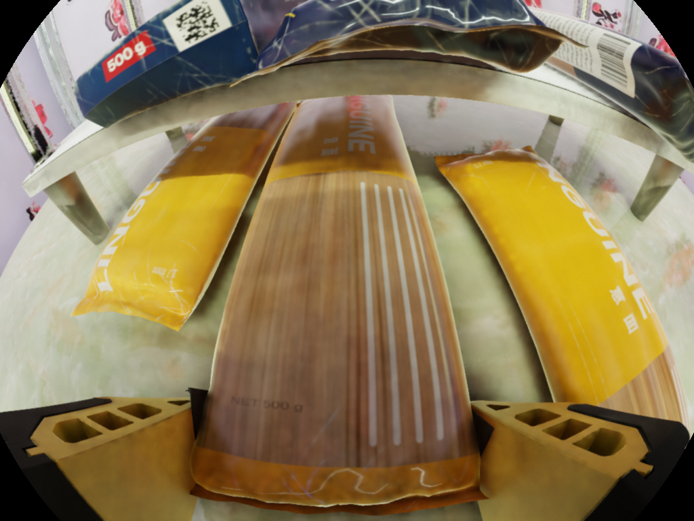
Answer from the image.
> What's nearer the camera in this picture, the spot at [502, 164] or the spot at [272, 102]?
the spot at [272, 102]
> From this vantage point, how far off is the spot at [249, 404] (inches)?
Roughly 2.4 inches from the viewpoint.
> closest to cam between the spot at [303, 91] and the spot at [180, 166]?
The spot at [303, 91], I think.
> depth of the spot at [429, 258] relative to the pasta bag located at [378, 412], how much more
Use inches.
Close to 1.4 inches.
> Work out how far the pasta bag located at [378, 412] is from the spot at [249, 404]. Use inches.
About 1.3 inches, straight-line.
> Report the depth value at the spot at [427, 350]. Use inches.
I'd say 2.8 inches.
